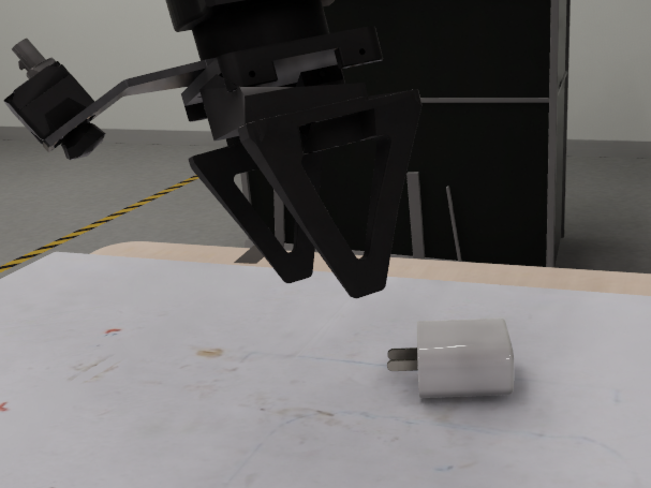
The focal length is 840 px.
Please determine whether the white usb charger plug at (447, 366) is closer to the camera than the spot at pixel (118, 266). True or false? -> True.
Please compute the straight-line distance between the white usb charger plug at (447, 366) and the spot at pixel (383, 246). Answer in a sentence. -> The distance of the white usb charger plug at (447, 366) from the spot at pixel (383, 246) is about 110 millimeters.
How much distance separates the camera from the spot at pixel (648, 352)? Answer in a sentence. -> The spot at pixel (648, 352) lies at roughly 452 millimeters from the camera.
Which is the more distant of the spot at pixel (497, 428) and the spot at pixel (383, 246)? Answer in a sentence. -> Comparing how far the spot at pixel (497, 428) and the spot at pixel (383, 246) are from the camera, the farther is the spot at pixel (497, 428).
what's the gap in depth from the spot at pixel (302, 8) to the spot at pixel (534, 215)
Answer in a sentence. -> With the spot at pixel (302, 8) set to zero depth, the spot at pixel (534, 215) sits at 1937 millimeters.
Camera-to-spot at pixel (227, 151) range? Answer in a sentence. -> The camera sees the spot at pixel (227, 151) at a depth of 420 millimeters.
Could you tell me how far apart the spot at pixel (227, 151) and the spot at pixel (648, 352) really are? Answer in a sentence. -> In the real scene, the spot at pixel (227, 151) and the spot at pixel (648, 352) are separated by 253 millimeters, point to point.
